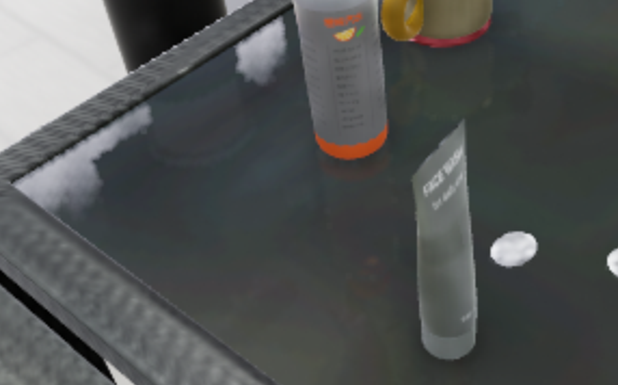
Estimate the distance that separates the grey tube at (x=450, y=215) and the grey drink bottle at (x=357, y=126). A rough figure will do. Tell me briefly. I'd say 21cm.
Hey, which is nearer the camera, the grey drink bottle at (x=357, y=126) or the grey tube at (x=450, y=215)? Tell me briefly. It looks like the grey tube is nearer.
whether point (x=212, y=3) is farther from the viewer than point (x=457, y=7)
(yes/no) yes
